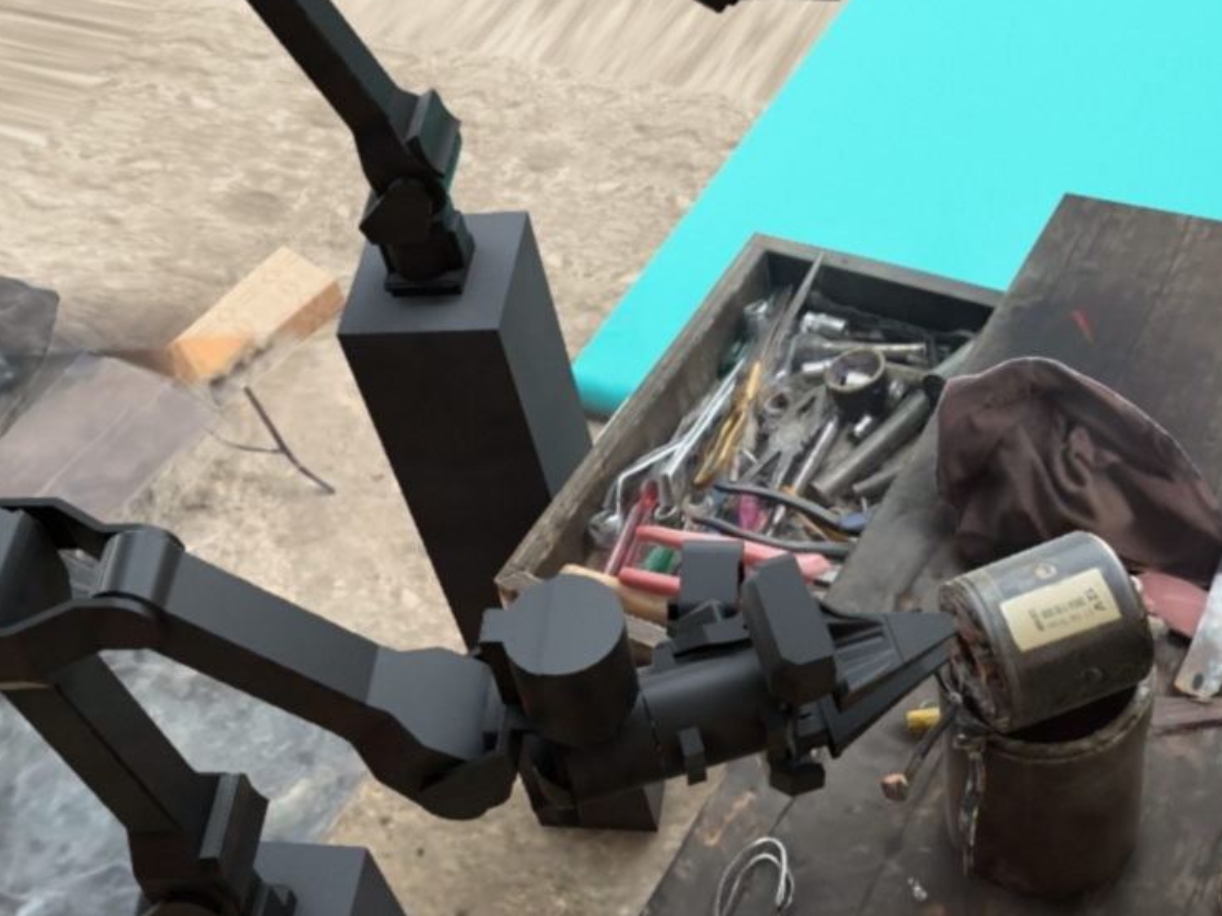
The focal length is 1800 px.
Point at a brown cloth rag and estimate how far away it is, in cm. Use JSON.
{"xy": [1037, 419], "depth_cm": 115.8}
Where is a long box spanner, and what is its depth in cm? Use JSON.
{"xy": [855, 463], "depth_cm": 138.2}
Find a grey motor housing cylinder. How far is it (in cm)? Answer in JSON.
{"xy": [1032, 601], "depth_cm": 89.2}
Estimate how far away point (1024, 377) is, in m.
1.159
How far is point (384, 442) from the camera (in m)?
1.589
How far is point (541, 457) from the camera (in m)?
1.575
